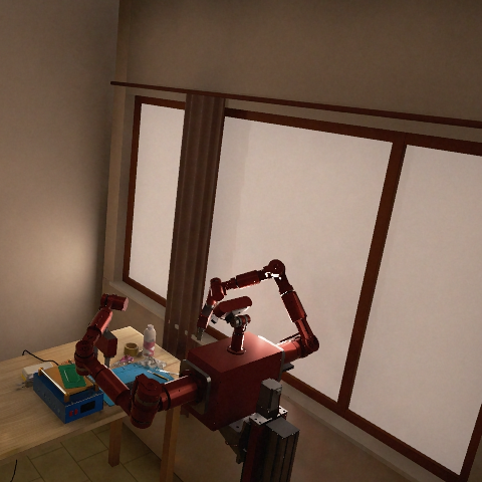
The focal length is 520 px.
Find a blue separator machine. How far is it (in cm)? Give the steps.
Position in the image: (60, 398)
Edges: (47, 368), (90, 414)
Span in pixels = sqrt((90 - 47)**2 + (414 - 368)**2) = 63 px
Actual span ~ 26.2 cm
Distance from the camera = focal length * actual span / span in pixels = 520 * 26.2 / 63 = 216.3 cm
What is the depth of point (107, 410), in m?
2.096
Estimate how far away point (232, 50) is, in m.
2.263
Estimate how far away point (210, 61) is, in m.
2.376
